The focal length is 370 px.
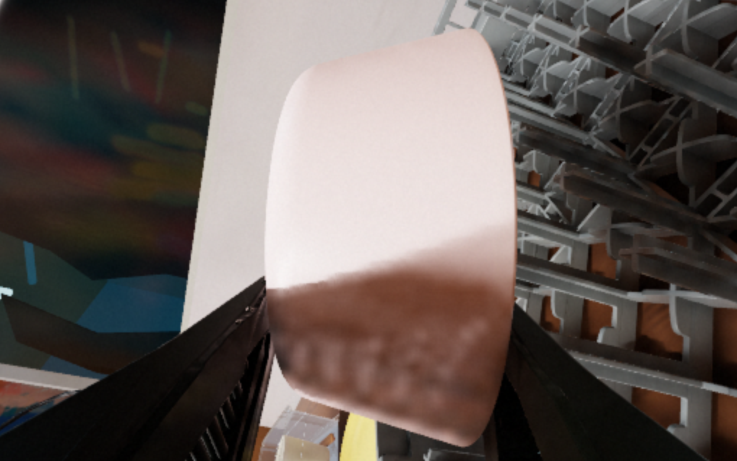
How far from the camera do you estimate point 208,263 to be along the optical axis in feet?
2.647

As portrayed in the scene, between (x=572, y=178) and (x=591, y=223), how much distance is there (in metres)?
0.104

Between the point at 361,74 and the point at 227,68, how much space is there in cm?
57.3

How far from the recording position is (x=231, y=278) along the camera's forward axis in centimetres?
83.5

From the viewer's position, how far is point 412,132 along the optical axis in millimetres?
70

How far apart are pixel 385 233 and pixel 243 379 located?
4.5 cm

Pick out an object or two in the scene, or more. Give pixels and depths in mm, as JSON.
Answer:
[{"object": "pale pink bowl", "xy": [435, 276], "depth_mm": 66}]

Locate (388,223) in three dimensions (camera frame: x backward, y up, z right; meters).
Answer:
(-0.068, 0.001, 0.003)

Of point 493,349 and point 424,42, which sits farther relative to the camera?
point 424,42

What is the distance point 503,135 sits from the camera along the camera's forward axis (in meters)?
0.066

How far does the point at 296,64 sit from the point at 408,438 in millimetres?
517

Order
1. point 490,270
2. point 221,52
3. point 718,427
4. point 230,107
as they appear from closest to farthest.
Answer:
point 490,270, point 718,427, point 221,52, point 230,107

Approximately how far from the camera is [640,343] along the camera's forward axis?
215 mm

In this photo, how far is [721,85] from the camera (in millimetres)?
143

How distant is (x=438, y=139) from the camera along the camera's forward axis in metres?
0.068

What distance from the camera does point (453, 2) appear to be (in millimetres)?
394

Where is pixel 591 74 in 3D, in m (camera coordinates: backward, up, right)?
(-0.280, 0.119, 0.169)

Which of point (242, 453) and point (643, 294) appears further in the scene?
point (643, 294)
